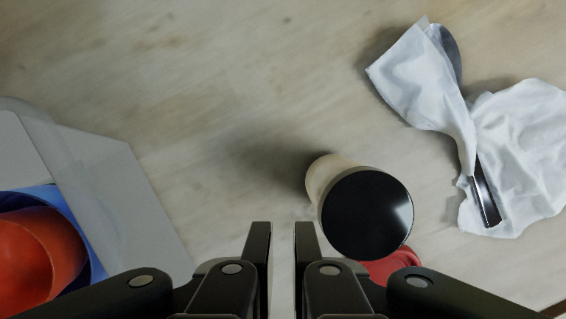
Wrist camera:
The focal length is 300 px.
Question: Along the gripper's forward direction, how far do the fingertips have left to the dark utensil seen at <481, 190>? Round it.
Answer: 0.14 meters

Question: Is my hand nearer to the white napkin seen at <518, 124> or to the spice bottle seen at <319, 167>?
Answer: the spice bottle

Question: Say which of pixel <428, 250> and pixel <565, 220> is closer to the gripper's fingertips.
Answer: pixel <428, 250>

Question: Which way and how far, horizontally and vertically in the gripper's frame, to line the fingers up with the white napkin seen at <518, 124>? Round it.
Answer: 0.20 meters to the right, 0.05 meters up

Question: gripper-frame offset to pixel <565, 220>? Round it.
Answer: 0.26 meters to the right, 0.04 meters down, 0.15 meters forward

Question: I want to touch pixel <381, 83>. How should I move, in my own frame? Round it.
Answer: 0.08 meters to the right, 0.08 meters up, 0.14 meters forward

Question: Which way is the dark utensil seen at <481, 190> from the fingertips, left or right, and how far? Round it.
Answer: 0.17 meters to the right

